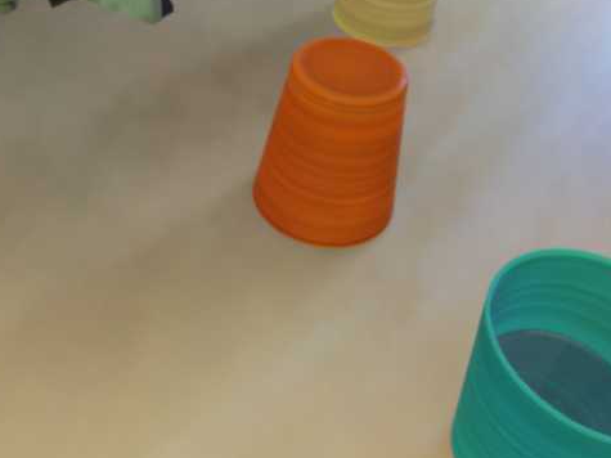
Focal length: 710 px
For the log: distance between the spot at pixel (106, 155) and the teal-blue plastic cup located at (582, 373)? Around 260 millimeters.
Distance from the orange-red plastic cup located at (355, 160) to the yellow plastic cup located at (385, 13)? About 201 millimeters.
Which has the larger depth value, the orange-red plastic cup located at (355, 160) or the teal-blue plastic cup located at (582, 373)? The orange-red plastic cup is farther.
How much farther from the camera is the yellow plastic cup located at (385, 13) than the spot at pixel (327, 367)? Looks like 175 millimeters.
